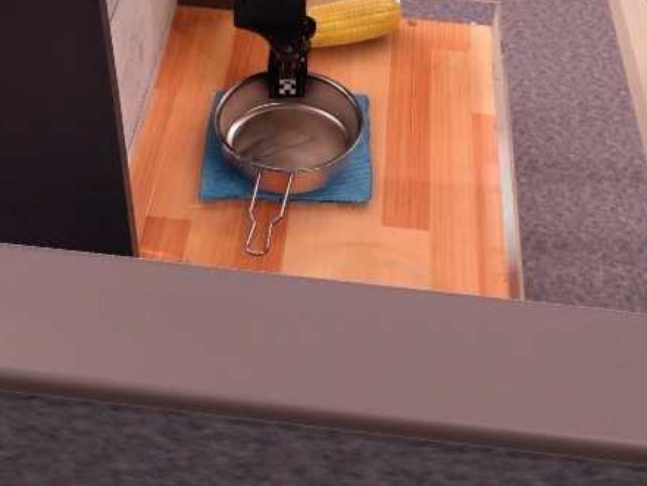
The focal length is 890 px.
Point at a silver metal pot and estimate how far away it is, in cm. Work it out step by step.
Pixel: (306, 131)
Edges: (234, 171), (360, 139)
Size in the image = √((360 - 234)² + (171 - 139)²) = 130 px
Physical size ≈ 8.4 cm
Depth = focal length × physical size / size in the image = 890 × 8.4 / 130 = 57.5 cm
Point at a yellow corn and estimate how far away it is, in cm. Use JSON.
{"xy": [343, 16], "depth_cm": 66.7}
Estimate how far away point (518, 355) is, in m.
0.239
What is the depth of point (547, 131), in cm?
141.7
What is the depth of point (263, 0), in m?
0.564
